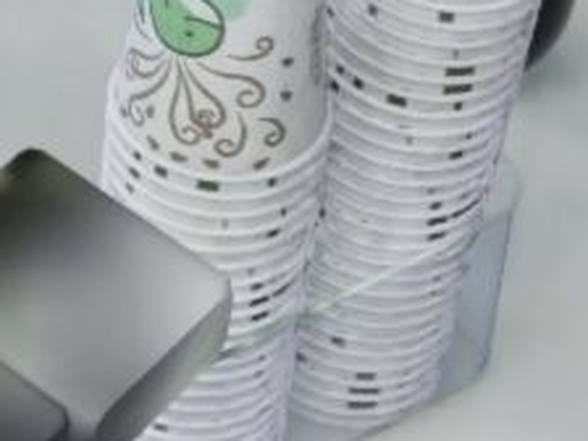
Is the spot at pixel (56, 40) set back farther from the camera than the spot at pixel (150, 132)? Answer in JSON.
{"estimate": true}

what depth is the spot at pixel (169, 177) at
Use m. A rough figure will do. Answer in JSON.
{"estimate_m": 1.2}

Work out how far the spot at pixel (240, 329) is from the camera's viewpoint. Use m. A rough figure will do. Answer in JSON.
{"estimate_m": 1.3}

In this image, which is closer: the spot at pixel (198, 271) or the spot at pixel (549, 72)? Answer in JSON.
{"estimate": "spot at pixel (198, 271)"}

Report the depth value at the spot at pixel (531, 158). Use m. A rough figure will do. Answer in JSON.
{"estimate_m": 1.5}

